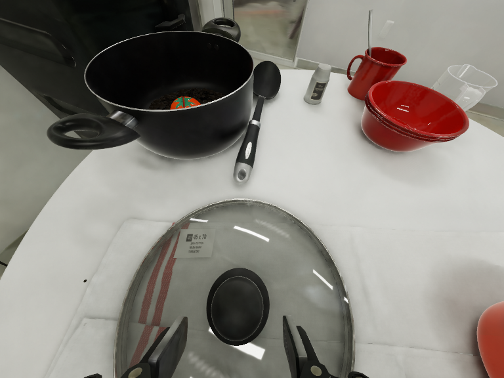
Relative to the end effector, the black cooking pot near <201, 57> falls on the left.
From the end effector fingertips to the grey pepper pot near <316, 92> it is 0.429 m.
The lateral and vertical move bringing the gripper in line with the surface at <396, 224> is 0.231 m right and 0.067 m up.
Relative to the jaws, the side-to-side position of the surface at <41, 254> is 0.256 m left.
With the gripper as reference, the surface at <329, 147> sits to the right.
